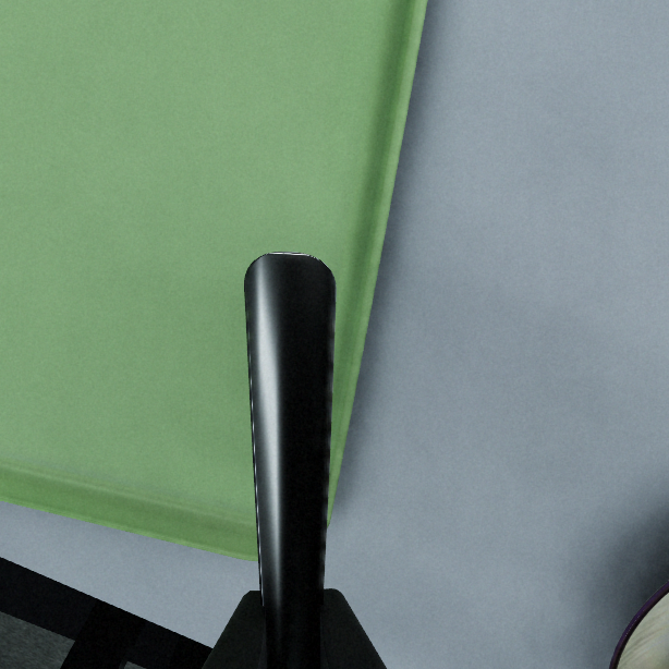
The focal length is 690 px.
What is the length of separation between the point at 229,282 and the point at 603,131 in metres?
0.12

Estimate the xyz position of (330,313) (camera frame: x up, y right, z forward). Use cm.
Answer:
(0.2, 0.0, 7.9)

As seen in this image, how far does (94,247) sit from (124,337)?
0.111 ft

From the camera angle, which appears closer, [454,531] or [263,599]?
[263,599]

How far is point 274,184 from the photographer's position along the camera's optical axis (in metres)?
0.20

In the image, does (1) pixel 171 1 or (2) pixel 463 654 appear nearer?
(1) pixel 171 1

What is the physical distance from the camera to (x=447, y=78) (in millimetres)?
182

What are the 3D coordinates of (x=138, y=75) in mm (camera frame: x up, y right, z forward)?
(73, -55, 192)

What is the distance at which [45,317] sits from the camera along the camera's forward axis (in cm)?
24.1

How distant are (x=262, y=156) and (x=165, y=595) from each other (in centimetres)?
21.1

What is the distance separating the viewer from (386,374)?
232mm

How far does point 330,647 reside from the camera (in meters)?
0.08

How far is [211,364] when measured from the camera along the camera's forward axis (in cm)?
23.9

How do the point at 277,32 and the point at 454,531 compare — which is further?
the point at 454,531

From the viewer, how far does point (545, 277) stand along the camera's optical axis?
206mm

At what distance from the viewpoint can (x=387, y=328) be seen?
0.733ft

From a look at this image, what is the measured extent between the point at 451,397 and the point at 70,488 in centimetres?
15.9
